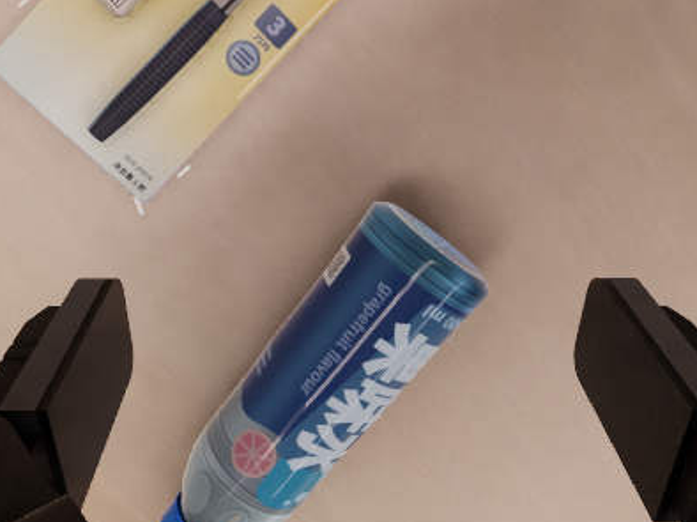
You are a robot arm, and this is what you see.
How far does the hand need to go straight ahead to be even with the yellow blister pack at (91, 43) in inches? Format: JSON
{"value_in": 7.9}
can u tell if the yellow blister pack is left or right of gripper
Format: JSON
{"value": "left"}
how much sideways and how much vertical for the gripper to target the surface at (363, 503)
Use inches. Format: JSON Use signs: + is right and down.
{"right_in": 0.8, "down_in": 9.6}
